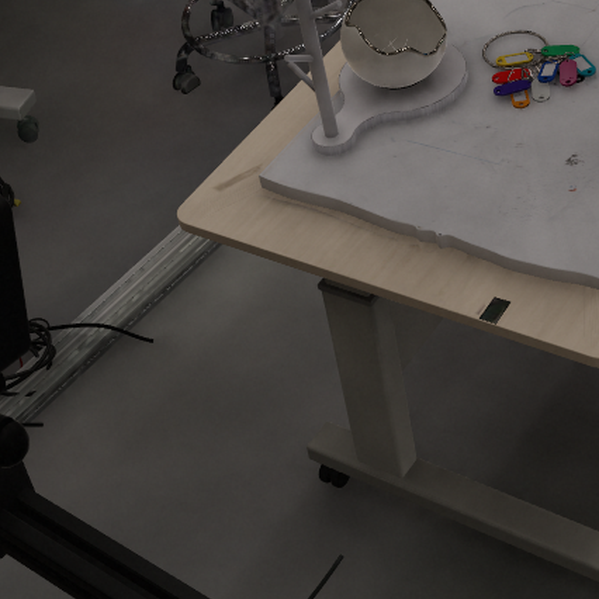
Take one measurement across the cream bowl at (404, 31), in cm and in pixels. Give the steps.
Actual size ≈ 13.3 cm
Opposite edges: (341, 28), (445, 50)
Apparent size = √((445 - 341)² + (50 - 28)²) = 106 px
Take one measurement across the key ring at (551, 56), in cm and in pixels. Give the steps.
Actual size ≈ 11.8 cm
Opposite edges: (492, 77), (579, 50)
Apparent size = √((579 - 492)² + (77 - 50)²) = 91 px
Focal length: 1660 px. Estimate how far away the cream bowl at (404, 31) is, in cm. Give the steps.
Depth = focal length · actual size / apparent size = 1660 · 13.3 / 106 = 208.3 cm
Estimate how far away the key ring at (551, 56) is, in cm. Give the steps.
Depth = focal length · actual size / apparent size = 1660 · 11.8 / 91 = 215.3 cm
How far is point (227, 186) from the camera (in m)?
2.094
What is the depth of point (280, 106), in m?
2.198
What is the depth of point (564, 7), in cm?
220.1
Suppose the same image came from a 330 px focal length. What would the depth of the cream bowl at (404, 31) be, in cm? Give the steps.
Depth = focal length · actual size / apparent size = 330 · 13.3 / 106 = 41.4 cm
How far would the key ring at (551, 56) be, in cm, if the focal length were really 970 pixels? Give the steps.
Depth = focal length · actual size / apparent size = 970 · 11.8 / 91 = 125.8 cm
